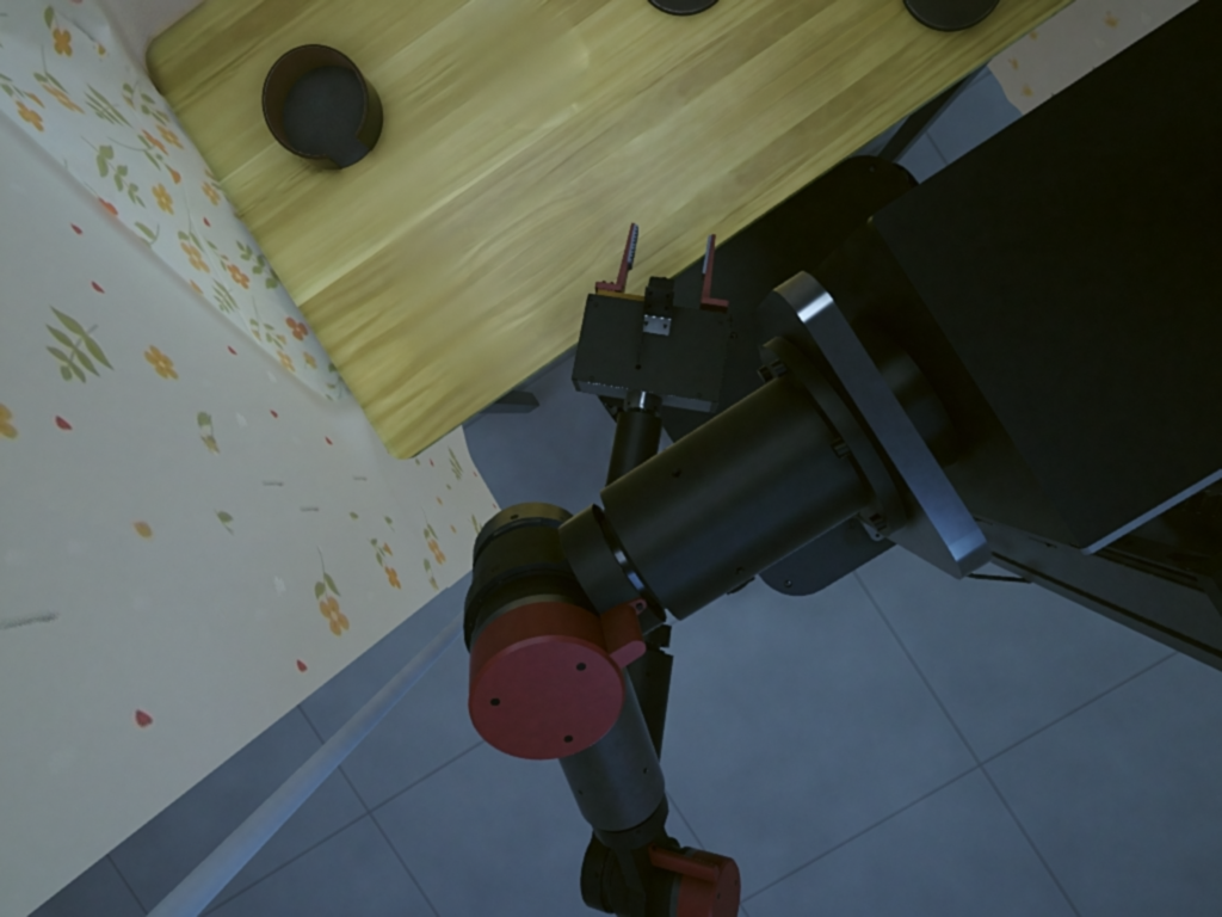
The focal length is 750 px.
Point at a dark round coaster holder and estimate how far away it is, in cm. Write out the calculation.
Pixel: (344, 103)
Edges: (279, 144), (361, 72)
Size in the image = √((361 - 279)² + (144 - 72)²) = 109 px
Actual size ≈ 12.0 cm
Distance from the camera = focal length · actual size / size in the image = 750 · 12.0 / 109 = 82.6 cm
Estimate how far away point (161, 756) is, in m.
0.405
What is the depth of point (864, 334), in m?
0.363
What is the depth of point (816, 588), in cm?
128.3
